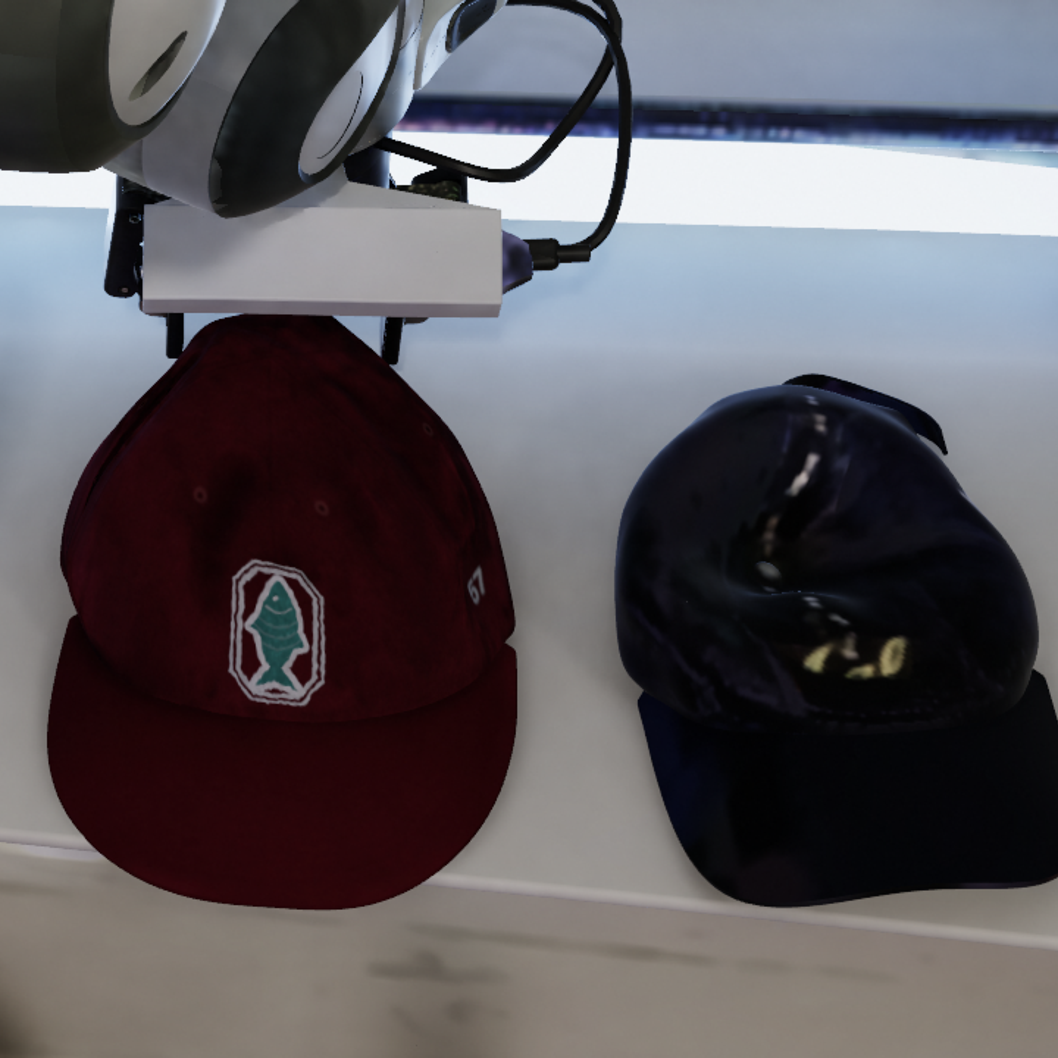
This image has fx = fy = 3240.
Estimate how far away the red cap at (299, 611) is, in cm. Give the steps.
Actual size ≈ 18.1 cm
Opposite edges: (70, 594), (514, 627)
Apparent size = sqrt((514 - 70)^2 + (627 - 594)^2) = 445 px
Depth = focal length * actual size / apparent size = 3240 * 18.1 / 445 = 131.8 cm
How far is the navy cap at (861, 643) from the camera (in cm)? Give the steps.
Actual size ≈ 16.4 cm
Opposite edges: (642, 693), (1034, 604)
Apparent size = sqrt((1034 - 642)^2 + (693 - 604)^2) = 402 px
Depth = focal length * actual size / apparent size = 3240 * 16.4 / 402 = 132.2 cm
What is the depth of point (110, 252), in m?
1.301
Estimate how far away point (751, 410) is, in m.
1.332
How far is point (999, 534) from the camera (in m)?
1.346
